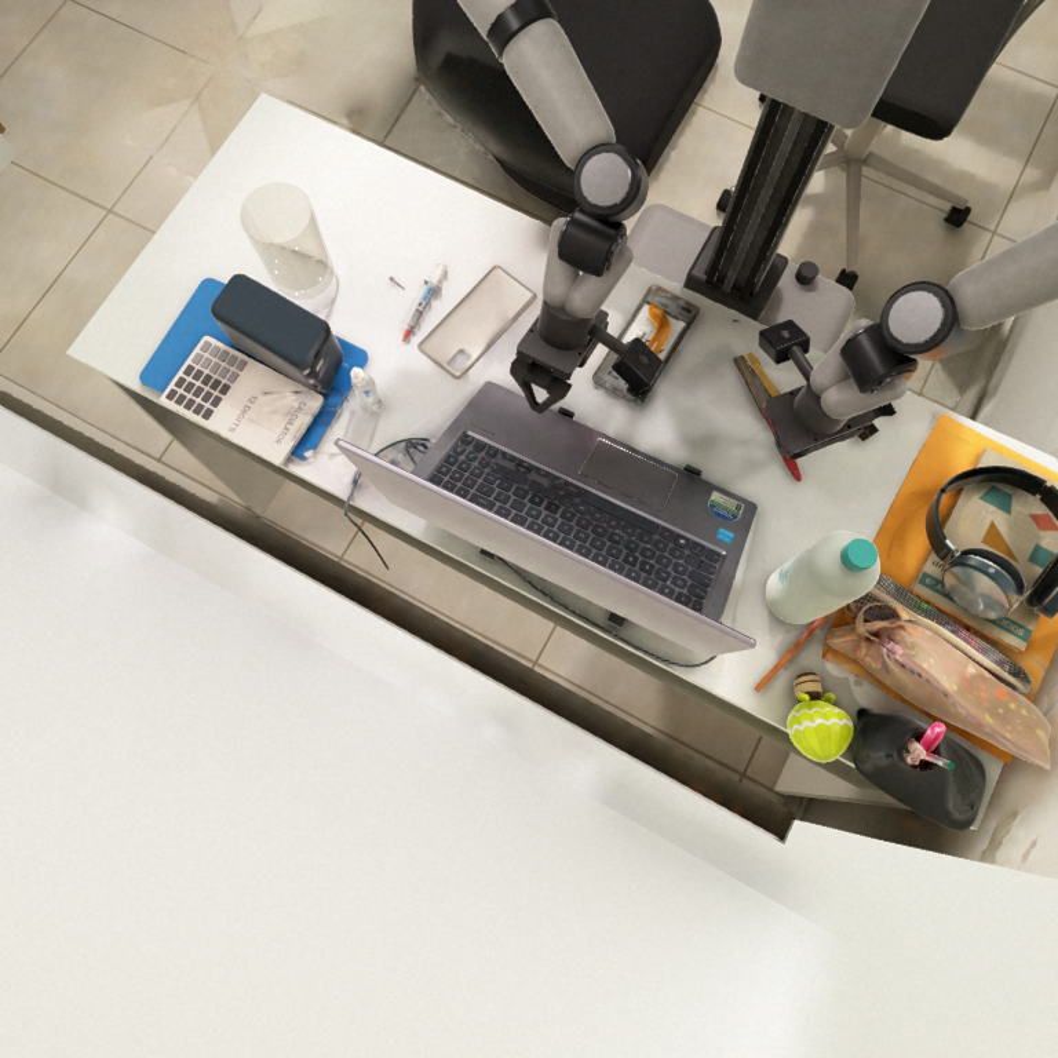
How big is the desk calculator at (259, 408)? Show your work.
Physical size ≈ 17.3 cm
Edges: (182, 367), (302, 432)
Size in pixels = √((302 - 182)² + (432 - 367)²) = 136 px
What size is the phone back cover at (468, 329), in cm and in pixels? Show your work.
Physical size ≈ 15.5 cm
Edges: (436, 364), (518, 279)
Size in pixels = √((518 - 436)² + (364 - 279)²) = 118 px
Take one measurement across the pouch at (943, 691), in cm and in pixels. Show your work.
Physical size ≈ 7.1 cm
Edges: (929, 712), (968, 657)
Size in pixels = √((968 - 929)² + (712 - 657)²) = 67 px
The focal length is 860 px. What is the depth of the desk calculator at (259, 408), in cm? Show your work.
Distance from the camera = focal length × physical size / size in pixels = 860 × 17.3 / 136 = 109.4 cm
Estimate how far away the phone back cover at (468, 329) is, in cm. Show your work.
Distance from the camera = focal length × physical size / size in pixels = 860 × 15.5 / 118 = 113.0 cm
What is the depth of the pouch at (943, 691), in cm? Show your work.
Distance from the camera = focal length × physical size / size in pixels = 860 × 7.1 / 67 = 91.1 cm
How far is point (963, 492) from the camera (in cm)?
100.8
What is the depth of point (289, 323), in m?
0.982
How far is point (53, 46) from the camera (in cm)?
208.2
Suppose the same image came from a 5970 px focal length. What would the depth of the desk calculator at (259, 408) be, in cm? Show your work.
Distance from the camera = focal length × physical size / size in pixels = 5970 × 17.3 / 136 = 759.4 cm
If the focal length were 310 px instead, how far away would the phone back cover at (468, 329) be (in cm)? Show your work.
Distance from the camera = focal length × physical size / size in pixels = 310 × 15.5 / 118 = 40.7 cm
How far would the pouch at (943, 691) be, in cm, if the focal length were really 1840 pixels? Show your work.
Distance from the camera = focal length × physical size / size in pixels = 1840 × 7.1 / 67 = 195.0 cm
